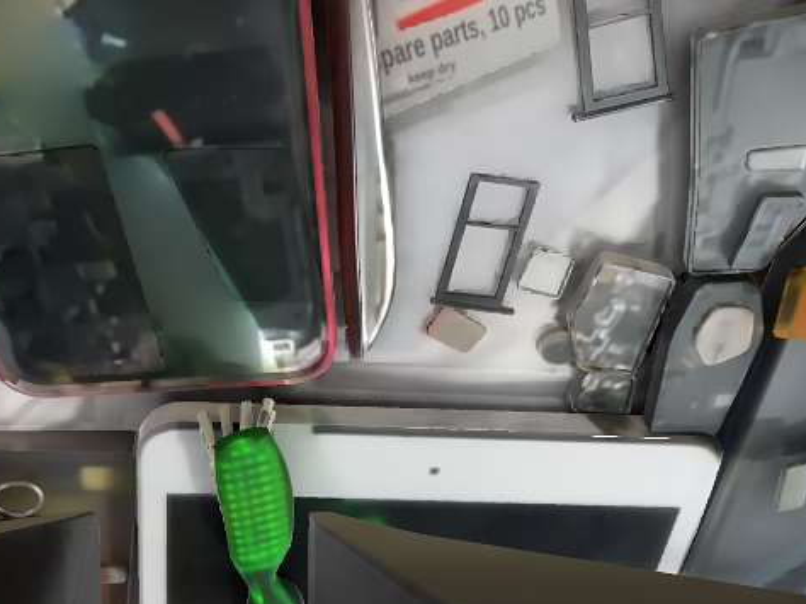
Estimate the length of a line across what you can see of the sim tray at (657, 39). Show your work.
Actual size ≈ 1.9 cm
Opposite edges: (623, 13), (623, 111)
Size in pixels = 111 - 13 = 98 px
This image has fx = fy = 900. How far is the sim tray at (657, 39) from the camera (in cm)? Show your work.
Depth = focal length · actual size / size in pixels = 900 · 1.9 / 98 = 17.4 cm
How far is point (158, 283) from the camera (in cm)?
19.1
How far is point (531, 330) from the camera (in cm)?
20.8
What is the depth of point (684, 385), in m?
0.200
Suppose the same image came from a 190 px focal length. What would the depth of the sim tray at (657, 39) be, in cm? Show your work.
Depth = focal length · actual size / size in pixels = 190 · 1.9 / 98 = 3.7 cm
